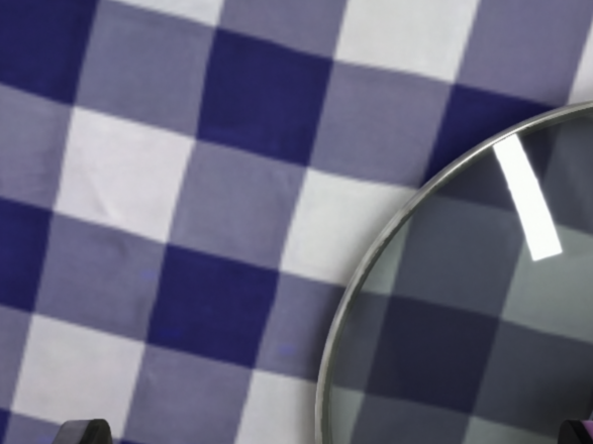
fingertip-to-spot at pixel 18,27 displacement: left: 4.3 inches, up: 2.2 inches, forward: 5.8 inches
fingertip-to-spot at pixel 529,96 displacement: right: 2.9 inches, up: 1.3 inches, forward: 5.7 inches
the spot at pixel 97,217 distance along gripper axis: 5.3 inches
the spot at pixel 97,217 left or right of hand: left
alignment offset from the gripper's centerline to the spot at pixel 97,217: left: 3.4 inches, down: 0.4 inches
